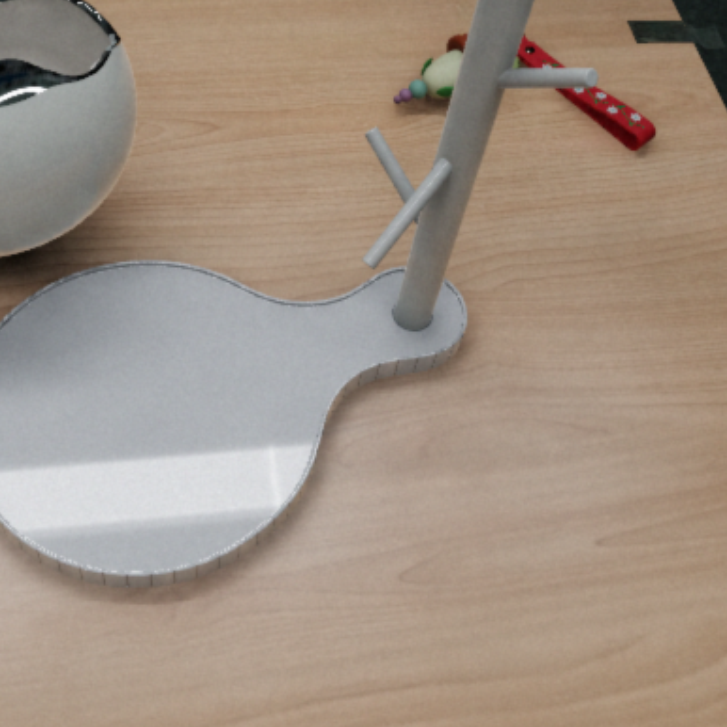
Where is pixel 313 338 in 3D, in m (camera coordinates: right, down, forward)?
(-0.025, -0.013, 0.568)

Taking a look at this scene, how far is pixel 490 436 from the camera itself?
567 mm

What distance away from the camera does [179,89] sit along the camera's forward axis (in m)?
0.664

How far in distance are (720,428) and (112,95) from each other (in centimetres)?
34.2

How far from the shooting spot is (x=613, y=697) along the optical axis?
50.4 centimetres

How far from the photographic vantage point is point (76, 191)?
1.625 feet

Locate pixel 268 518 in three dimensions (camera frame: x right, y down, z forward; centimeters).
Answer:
(-4.3, 7.0, 51.4)

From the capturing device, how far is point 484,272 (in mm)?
621

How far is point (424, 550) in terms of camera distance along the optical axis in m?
0.530

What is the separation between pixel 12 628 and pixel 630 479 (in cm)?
29.7

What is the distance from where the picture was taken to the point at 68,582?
0.501 meters

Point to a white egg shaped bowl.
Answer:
(46, 136)

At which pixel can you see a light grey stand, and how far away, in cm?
(196,456), 52.6 cm

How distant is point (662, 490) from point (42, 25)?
381mm

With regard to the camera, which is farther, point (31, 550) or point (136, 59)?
point (136, 59)

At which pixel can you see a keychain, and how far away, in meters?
(597, 102), 0.687 meters

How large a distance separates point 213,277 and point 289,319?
4.5cm

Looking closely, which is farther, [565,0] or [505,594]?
[565,0]

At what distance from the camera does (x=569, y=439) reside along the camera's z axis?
571 millimetres
